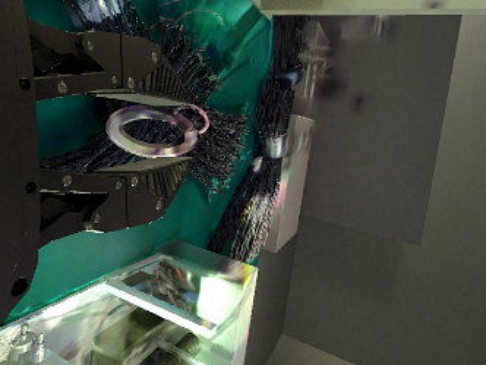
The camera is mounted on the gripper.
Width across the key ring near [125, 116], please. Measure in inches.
About 1.5 in
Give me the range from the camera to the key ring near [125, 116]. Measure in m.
About 0.189 m
